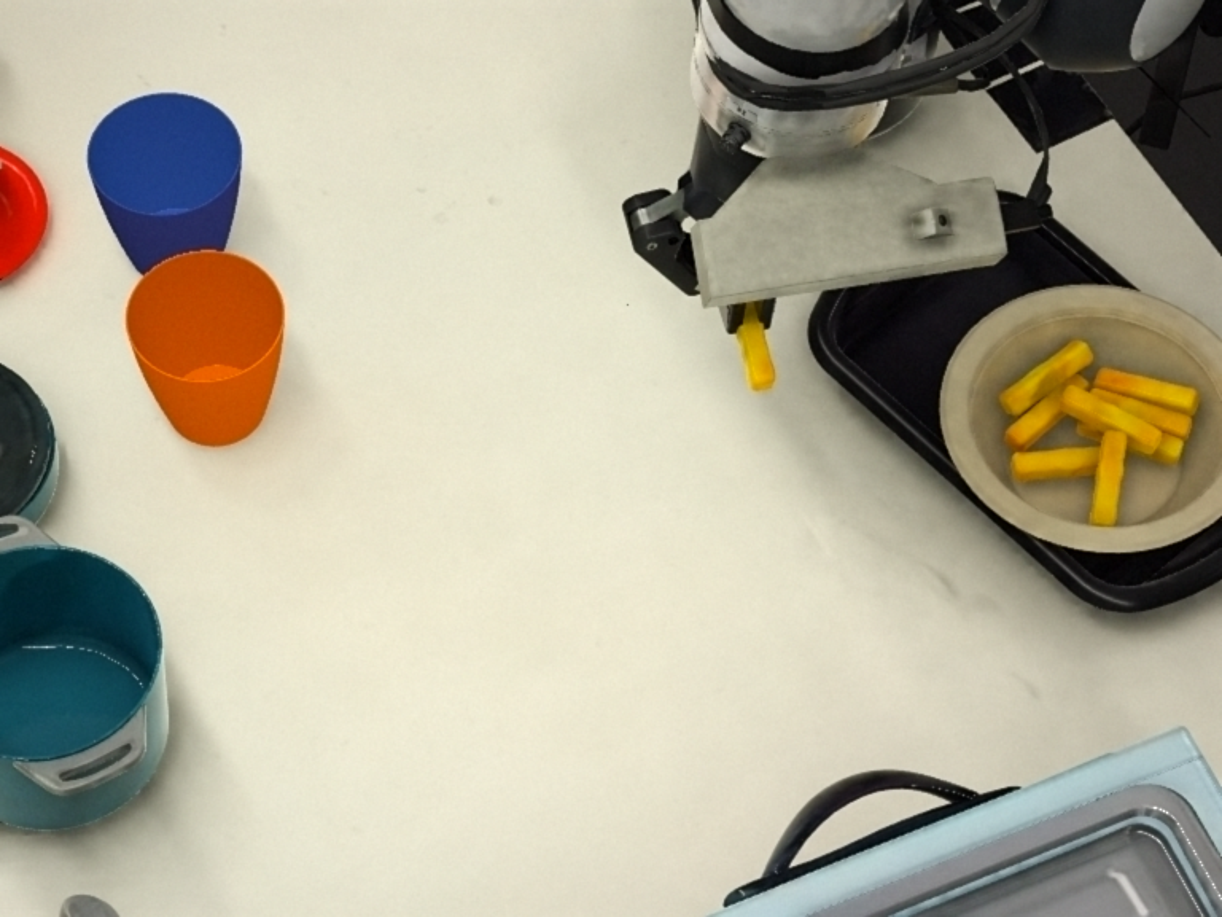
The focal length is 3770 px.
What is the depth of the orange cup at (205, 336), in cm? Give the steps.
Actual span ≈ 9.9 cm
Opposite edges: (205, 250), (205, 445)
Span in the image = 445 - 250 = 195 px
Distance = focal length * actual span / span in the image = 3770 * 9.9 / 195 = 191.4 cm
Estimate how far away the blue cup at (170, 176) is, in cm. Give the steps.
Actual span ≈ 7.6 cm
Opposite edges: (98, 198), (241, 155)
Span in the image = sqrt((241 - 98)^2 + (198 - 155)^2) = 149 px
Distance = focal length * actual span / span in the image = 3770 * 7.6 / 149 = 192.3 cm
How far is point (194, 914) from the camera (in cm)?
175.1
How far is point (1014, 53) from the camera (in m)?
2.037
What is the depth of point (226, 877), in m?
1.762
